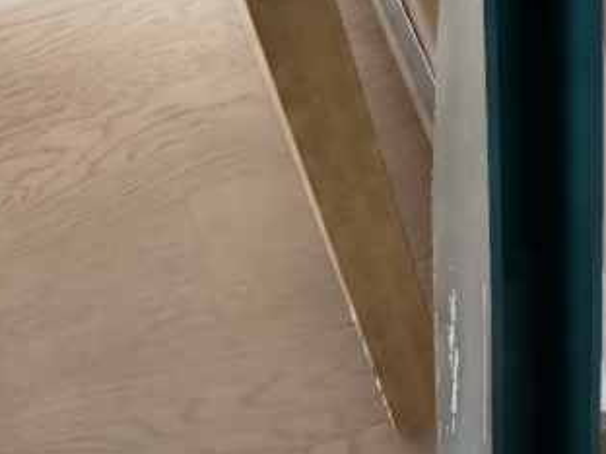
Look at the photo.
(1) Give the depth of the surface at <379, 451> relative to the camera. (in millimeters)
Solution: ~1087 mm.
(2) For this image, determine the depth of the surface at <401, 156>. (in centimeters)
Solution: ~125.2 cm.
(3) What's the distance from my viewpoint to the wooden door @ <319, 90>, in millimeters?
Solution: ~844 mm.
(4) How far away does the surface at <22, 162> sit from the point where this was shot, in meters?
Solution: ~1.349 m.
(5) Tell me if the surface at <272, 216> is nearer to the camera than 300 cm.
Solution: Yes.
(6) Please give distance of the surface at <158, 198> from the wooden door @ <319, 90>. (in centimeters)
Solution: ~46.0 cm.
